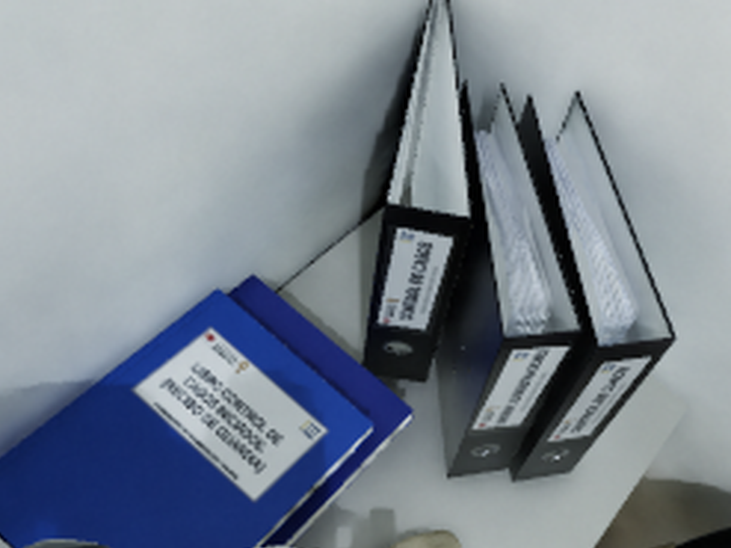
camera distance difference pixel (353, 451) vs pixel (155, 176)	12.7 cm
estimated depth of the black binder at (412, 271)	83.2 cm
pixel (696, 45) range from camera	70.0 cm
pixel (329, 496) depth (from camera)	89.5 cm
lens-to-pixel (300, 487) distance	86.6 cm
